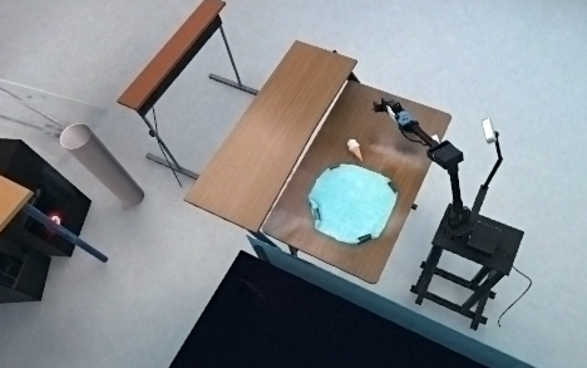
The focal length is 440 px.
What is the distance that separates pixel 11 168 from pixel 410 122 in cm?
177.5

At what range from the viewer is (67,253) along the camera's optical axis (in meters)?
2.451

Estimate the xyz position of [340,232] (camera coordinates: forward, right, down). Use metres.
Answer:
(1.565, 0.174, 0.178)

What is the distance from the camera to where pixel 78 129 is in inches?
86.16

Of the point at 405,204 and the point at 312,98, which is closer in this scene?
the point at 405,204

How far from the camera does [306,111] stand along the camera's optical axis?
1.700 metres

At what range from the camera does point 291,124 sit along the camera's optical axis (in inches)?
65.95

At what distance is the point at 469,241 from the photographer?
1490 millimetres

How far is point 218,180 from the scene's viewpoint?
1.590 meters

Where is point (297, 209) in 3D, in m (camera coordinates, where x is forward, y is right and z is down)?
(1.638, 0.021, 0.095)

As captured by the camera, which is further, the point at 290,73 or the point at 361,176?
the point at 290,73

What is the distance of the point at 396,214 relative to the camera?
1579mm

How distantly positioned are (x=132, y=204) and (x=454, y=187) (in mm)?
1880

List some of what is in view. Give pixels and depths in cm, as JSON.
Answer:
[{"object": "turquoise cloth", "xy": [344, 216], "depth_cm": 159.5}]

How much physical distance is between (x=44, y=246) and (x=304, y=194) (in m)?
1.540

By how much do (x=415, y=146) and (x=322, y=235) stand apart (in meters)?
0.528

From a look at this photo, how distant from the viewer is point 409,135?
1.745 metres

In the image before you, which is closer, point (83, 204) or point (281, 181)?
point (281, 181)
